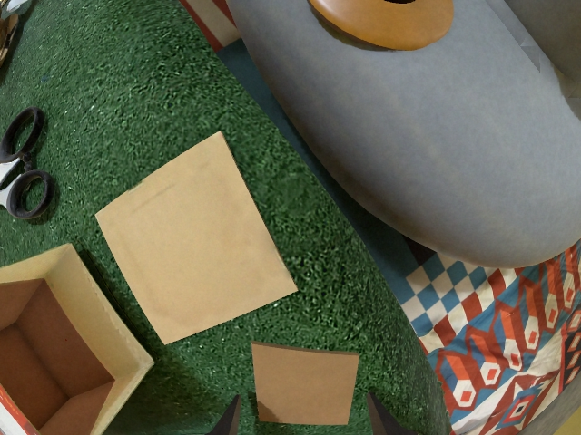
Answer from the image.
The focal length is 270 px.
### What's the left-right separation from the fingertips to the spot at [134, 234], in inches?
Left 3.0 in

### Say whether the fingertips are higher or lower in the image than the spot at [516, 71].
Lower

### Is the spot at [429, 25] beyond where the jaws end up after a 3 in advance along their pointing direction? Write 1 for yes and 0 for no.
0

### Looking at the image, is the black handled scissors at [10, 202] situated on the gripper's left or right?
Left

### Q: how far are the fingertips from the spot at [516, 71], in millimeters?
227 mm

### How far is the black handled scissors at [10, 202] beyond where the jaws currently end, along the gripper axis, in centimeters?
0.7 cm

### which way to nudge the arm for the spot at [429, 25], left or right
Right

